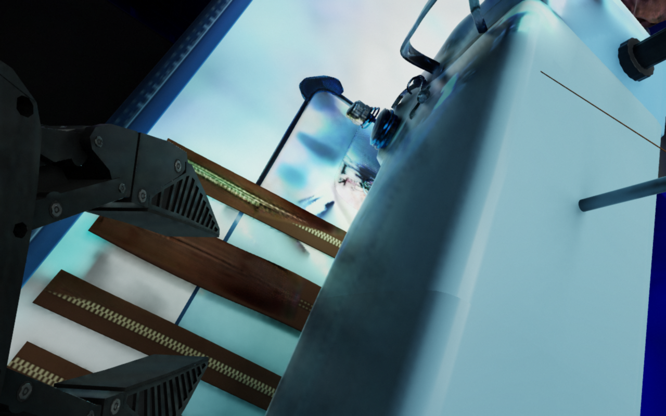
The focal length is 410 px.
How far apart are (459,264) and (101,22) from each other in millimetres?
834

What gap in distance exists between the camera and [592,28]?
176 mm

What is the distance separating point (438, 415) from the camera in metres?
0.099

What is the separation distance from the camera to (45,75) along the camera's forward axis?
66.9cm

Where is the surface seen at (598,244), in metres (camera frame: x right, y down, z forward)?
(0.091, 0.012, 0.140)

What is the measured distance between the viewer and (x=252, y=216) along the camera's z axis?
0.308 m

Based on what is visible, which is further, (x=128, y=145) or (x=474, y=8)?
(x=474, y=8)

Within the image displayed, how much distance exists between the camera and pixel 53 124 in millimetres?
656

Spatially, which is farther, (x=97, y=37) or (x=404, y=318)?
(x=97, y=37)

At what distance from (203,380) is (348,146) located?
216 mm

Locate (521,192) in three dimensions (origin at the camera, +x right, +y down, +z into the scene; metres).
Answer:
(0.059, -0.005, 0.129)

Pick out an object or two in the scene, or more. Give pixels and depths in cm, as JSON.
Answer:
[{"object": "brown zipper strip", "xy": [151, 340], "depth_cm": 26.0}, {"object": "light-blue sewing machine", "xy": [357, 118], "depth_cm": 22.4}]

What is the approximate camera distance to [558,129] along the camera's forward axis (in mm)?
143

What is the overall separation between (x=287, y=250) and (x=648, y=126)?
0.230m

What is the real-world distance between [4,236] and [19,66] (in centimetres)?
77.1

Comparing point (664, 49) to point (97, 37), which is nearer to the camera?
point (664, 49)

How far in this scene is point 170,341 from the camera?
0.264 metres

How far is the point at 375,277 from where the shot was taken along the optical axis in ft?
0.463
